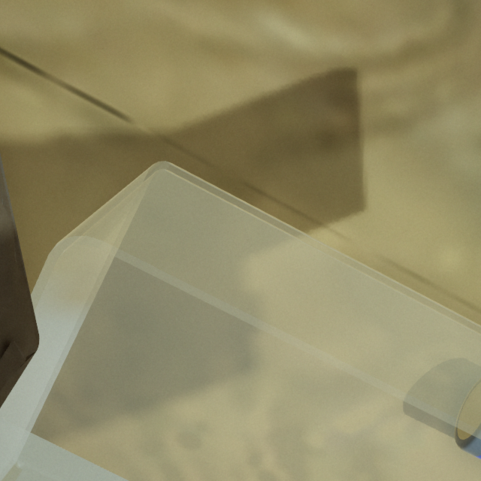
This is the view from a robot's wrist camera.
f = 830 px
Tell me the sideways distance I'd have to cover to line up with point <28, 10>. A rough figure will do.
left 6cm

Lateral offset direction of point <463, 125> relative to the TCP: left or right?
right

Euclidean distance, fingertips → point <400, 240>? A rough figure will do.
7cm

